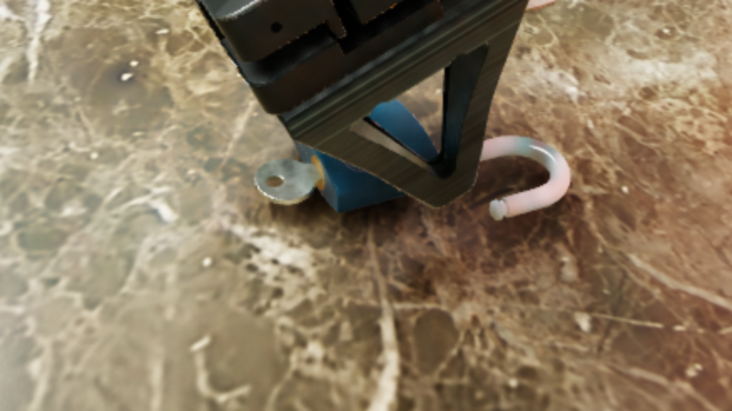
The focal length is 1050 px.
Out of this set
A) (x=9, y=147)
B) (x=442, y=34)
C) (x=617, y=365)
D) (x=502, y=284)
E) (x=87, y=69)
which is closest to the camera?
(x=442, y=34)

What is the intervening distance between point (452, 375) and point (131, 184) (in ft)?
0.371

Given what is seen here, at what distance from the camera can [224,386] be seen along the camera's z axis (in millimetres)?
252

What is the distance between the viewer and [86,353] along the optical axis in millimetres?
259

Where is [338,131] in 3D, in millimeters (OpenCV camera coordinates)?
(-6, -17, 234)

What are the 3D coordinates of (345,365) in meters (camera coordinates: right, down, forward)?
(-0.005, 0.039, 0.258)

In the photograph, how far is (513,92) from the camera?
347 millimetres

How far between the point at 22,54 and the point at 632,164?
0.672 ft

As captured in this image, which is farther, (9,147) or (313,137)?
(9,147)

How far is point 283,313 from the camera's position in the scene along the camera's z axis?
27.0cm

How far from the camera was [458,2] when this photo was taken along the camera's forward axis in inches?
8.96

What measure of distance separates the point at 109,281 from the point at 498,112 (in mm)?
135

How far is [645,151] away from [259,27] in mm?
160

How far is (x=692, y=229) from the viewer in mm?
298

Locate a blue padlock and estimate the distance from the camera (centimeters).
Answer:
[554,161], 30.4 centimeters

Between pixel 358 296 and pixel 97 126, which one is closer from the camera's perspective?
pixel 358 296

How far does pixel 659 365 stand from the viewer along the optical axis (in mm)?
260

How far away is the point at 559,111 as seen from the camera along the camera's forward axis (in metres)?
0.340
